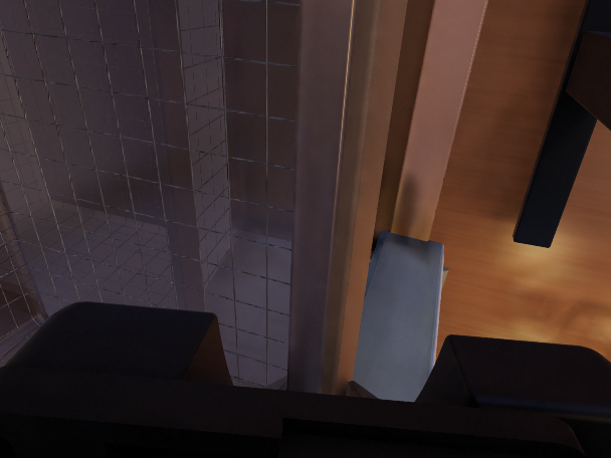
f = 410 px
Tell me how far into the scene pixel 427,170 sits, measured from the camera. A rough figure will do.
76 cm

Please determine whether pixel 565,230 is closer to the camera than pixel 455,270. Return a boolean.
true

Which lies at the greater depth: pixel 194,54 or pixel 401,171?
pixel 401,171

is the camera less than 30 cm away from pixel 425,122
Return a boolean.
false

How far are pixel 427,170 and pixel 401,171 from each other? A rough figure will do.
5 cm

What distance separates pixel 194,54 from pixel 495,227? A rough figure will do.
68 cm

